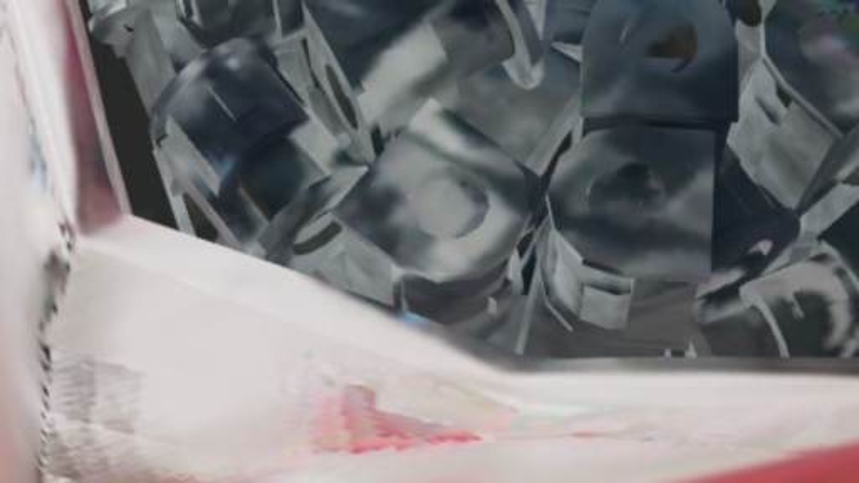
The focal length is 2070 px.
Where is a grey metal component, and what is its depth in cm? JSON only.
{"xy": [646, 249], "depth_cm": 35.8}
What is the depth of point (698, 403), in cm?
35.0
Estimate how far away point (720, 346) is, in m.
0.395
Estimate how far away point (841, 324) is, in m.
0.393
